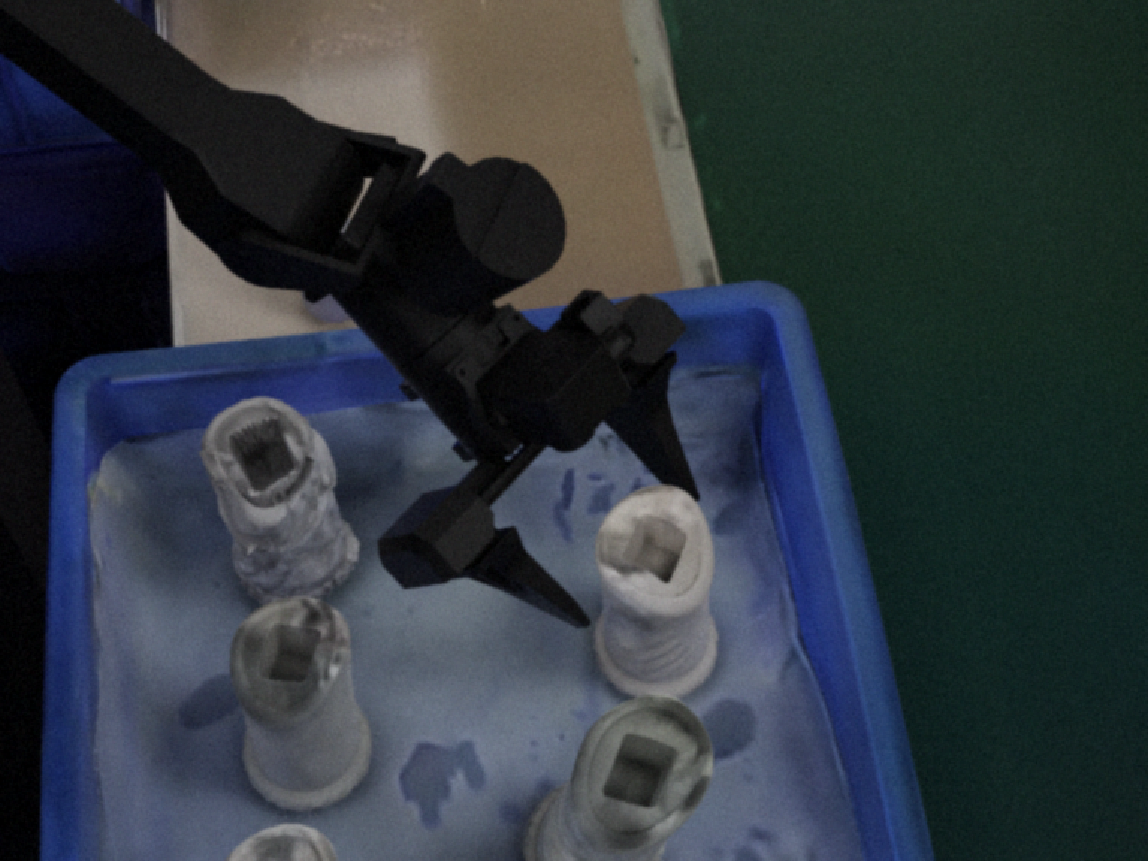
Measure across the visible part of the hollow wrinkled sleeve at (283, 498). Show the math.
True size ≈ 5.9 cm
Opposite edges: (222, 517), (336, 483)
Apparent size = sqrt((336 - 222)^2 + (517 - 483)^2) = 119 px
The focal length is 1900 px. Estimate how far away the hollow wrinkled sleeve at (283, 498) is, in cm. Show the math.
Depth = focal length * true size / apparent size = 1900 * 5.9 / 119 = 94.2 cm
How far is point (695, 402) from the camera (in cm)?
108.9
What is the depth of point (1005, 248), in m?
1.201
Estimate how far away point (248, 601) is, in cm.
104.6
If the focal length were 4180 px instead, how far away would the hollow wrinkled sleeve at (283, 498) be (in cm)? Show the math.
Depth = focal length * true size / apparent size = 4180 * 5.9 / 119 = 207.2 cm
